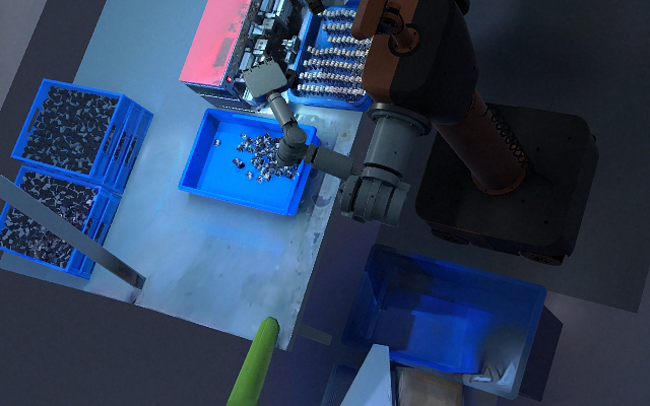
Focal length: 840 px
Relative to the camera, the blue bin @ column 496, row 338 sits at a depth of 2.60 meters.
From the viewpoint of this photo, the point at column 434, row 81 is 2.02 meters away.
The actual distance between the blue bin @ column 496, row 338 and the point at column 463, row 197 is close to 0.53 meters.
From the lens, the point at column 243, row 136 is about 2.79 meters away.
In this image, the depth of the point at column 104, row 227 is roughly 2.92 meters.
The direct distance between the point at column 320, row 76 and the point at column 243, row 136 works out to 0.33 meters.
Straight-line distance, the point at column 434, row 81 to the point at column 52, row 247: 1.55 meters.
The camera is separated from the point at column 202, row 148 by 2.83 meters.
